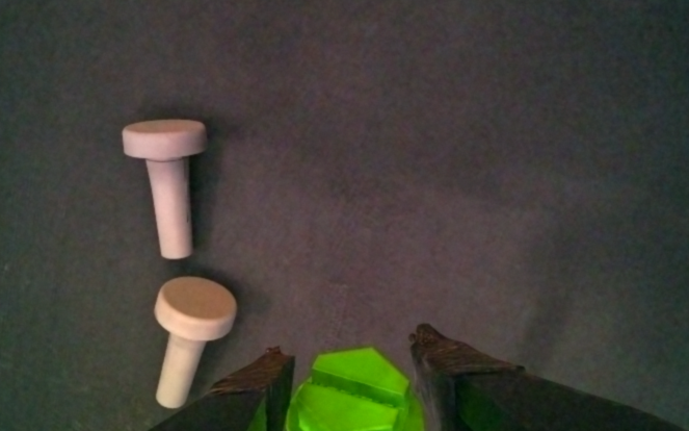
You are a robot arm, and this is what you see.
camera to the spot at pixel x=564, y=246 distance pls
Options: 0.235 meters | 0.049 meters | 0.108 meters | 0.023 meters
0.235 meters

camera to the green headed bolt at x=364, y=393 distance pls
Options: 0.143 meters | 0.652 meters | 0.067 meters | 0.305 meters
0.143 meters

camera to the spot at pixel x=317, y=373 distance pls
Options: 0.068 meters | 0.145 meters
0.145 meters

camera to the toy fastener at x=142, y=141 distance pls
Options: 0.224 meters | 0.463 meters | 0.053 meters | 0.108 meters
0.224 meters

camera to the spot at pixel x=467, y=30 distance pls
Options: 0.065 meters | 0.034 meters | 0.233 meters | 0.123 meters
0.233 meters

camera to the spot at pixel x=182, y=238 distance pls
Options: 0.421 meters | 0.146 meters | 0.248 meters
0.248 meters

